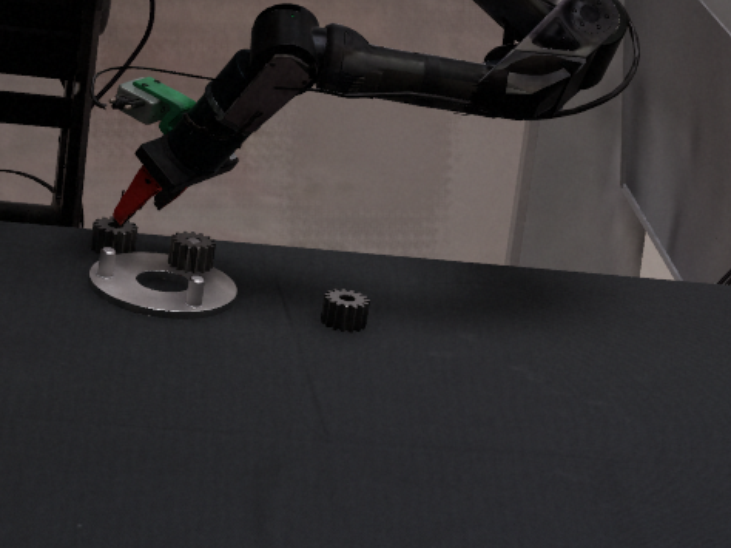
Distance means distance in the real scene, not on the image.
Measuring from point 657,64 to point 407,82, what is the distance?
1854 mm

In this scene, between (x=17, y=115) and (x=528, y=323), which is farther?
(x=17, y=115)

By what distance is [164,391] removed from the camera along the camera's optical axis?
2784mm

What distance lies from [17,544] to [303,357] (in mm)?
485

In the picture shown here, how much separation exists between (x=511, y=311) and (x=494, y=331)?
5.9cm

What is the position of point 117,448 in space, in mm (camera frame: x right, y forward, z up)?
(-203, 2665, -143)

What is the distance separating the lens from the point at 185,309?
9.640ft

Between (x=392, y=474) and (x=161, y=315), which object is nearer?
(x=392, y=474)

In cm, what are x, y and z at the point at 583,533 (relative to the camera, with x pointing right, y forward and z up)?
(17.8, 264.8, -21.2)

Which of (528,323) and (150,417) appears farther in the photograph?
(528,323)

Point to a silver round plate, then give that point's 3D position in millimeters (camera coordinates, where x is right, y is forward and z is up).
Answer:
(110,267), at (-235, 2977, 6)

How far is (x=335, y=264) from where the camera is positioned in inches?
122.76

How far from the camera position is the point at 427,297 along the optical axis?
3.077 meters

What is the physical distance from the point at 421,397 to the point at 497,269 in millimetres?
346

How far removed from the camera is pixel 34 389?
274.7 centimetres

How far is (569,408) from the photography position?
9.454 ft

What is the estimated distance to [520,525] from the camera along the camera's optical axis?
264.4cm

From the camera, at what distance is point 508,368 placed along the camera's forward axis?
294.5 centimetres

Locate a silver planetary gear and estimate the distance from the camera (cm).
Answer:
[179,244], 302.0 cm
